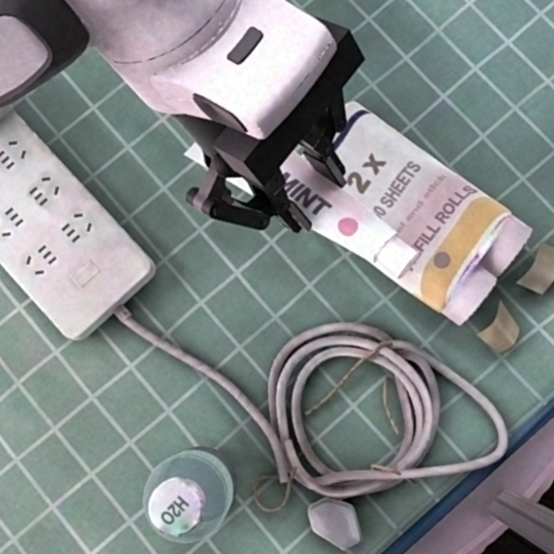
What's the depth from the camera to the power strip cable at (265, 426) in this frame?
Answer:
Maybe 65.9 centimetres.
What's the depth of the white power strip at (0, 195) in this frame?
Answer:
Maybe 67.9 centimetres.
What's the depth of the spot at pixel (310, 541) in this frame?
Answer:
Maybe 66.4 centimetres.
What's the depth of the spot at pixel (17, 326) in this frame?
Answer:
Maybe 69.4 centimetres.
